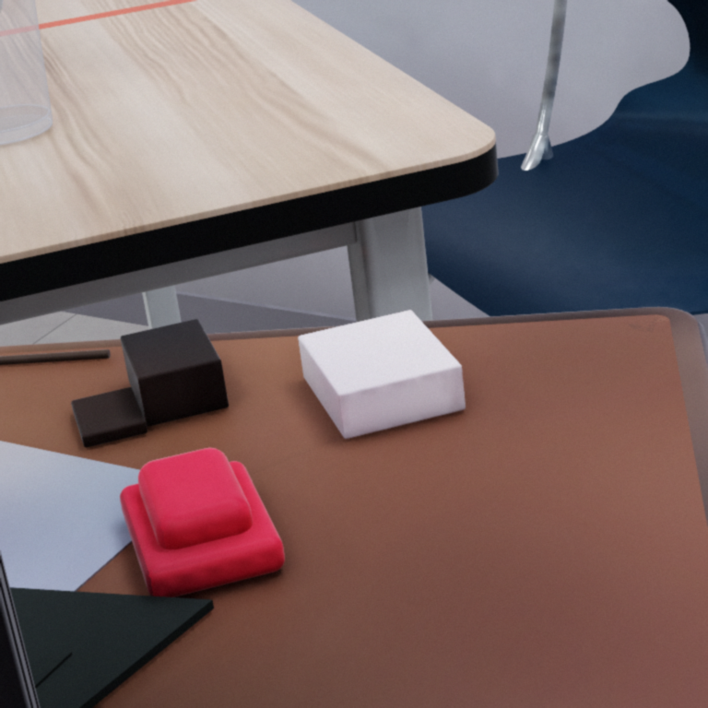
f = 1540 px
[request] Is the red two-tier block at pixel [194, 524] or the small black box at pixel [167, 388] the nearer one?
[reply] the red two-tier block
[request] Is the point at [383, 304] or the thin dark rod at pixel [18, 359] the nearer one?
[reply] the thin dark rod at pixel [18, 359]
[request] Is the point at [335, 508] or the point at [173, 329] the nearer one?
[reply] the point at [335, 508]
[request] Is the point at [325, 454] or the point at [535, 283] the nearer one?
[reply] the point at [325, 454]
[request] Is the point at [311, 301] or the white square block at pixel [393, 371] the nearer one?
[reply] the white square block at pixel [393, 371]
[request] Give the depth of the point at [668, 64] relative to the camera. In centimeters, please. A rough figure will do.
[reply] 190 cm
